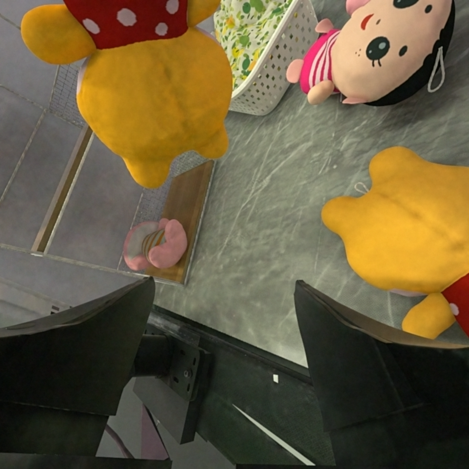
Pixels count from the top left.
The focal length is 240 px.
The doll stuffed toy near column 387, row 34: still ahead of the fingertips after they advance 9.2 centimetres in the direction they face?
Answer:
yes
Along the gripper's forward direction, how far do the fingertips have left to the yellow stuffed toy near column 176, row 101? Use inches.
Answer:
3.8 inches
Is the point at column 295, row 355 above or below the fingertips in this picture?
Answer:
below
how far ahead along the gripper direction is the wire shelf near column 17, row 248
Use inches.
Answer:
5.0 inches
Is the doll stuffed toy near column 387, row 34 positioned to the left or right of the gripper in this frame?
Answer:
right
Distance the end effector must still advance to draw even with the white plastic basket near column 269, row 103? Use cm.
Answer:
41.6 centimetres
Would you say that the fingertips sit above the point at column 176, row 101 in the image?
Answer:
no
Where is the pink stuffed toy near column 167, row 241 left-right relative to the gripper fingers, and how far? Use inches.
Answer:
left: 5.2 inches
